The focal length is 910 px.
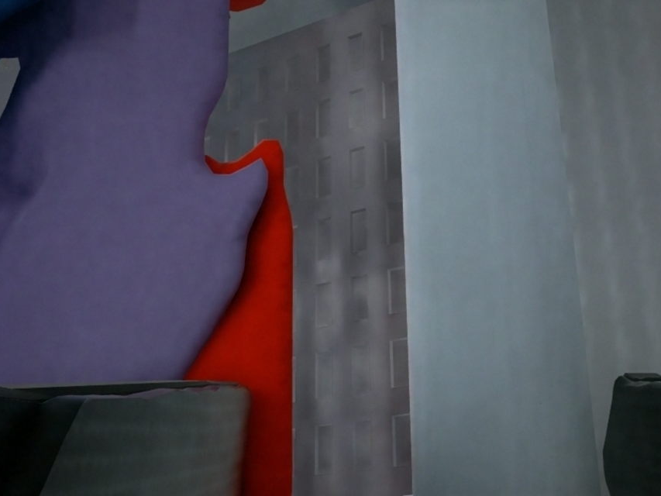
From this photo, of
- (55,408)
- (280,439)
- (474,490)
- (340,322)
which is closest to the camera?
(55,408)

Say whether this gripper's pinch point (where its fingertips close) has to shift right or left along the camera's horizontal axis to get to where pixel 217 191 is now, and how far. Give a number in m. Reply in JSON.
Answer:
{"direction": "left", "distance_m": 0.023}

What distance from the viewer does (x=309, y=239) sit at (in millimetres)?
207

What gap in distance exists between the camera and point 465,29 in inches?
3.20

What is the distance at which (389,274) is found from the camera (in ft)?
0.635

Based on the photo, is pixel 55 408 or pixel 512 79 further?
pixel 512 79

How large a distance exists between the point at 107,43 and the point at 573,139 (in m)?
0.108

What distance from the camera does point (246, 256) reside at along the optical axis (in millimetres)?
102

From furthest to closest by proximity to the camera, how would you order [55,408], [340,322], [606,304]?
[340,322]
[606,304]
[55,408]

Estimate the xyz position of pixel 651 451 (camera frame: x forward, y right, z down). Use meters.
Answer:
(0.085, 0.030, 0.019)

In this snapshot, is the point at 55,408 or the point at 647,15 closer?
the point at 55,408

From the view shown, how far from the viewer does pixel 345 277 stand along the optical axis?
7.80 inches

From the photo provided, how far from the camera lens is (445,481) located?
0.068 meters

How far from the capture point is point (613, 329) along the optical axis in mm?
168

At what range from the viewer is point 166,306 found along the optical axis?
0.318 ft

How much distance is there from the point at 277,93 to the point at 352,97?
0.071 feet

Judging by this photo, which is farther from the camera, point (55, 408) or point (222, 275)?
point (222, 275)

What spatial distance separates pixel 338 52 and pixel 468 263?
0.512 feet

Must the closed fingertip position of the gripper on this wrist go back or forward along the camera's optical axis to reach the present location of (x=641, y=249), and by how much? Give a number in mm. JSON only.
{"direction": "forward", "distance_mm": 76}

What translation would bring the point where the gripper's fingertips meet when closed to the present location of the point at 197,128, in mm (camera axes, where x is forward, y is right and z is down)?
(14, -26, -25)

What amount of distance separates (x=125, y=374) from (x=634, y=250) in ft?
0.361

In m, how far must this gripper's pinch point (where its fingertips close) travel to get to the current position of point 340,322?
0.100

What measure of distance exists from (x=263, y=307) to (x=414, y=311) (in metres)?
0.027

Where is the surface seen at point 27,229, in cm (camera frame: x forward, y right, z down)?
(10.4, -3.4, -0.2)

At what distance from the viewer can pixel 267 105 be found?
0.228 metres

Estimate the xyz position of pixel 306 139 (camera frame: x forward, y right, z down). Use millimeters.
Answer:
(217, -6, -26)
